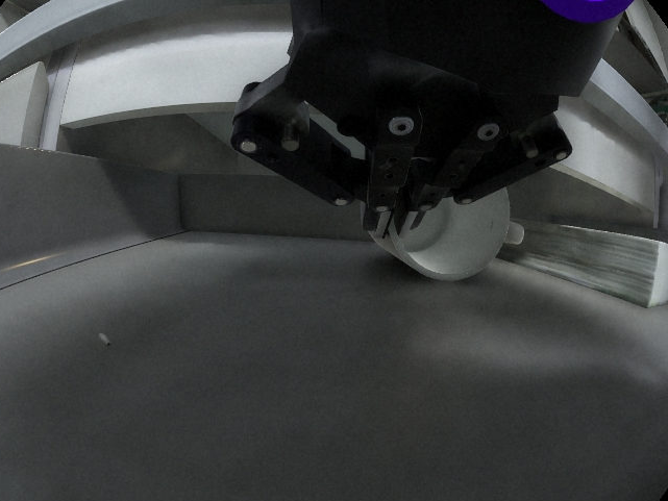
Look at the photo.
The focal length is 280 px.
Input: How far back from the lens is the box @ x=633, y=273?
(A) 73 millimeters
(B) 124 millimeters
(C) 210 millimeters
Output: B
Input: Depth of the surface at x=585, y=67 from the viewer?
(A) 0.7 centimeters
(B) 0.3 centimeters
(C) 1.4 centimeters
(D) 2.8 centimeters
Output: D
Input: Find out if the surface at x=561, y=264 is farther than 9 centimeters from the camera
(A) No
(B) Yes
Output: B
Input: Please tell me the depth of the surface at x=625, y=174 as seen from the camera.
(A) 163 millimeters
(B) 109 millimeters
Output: A
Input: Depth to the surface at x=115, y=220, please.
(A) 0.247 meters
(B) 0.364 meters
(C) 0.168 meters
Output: C
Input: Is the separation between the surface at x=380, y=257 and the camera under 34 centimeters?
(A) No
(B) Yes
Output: B
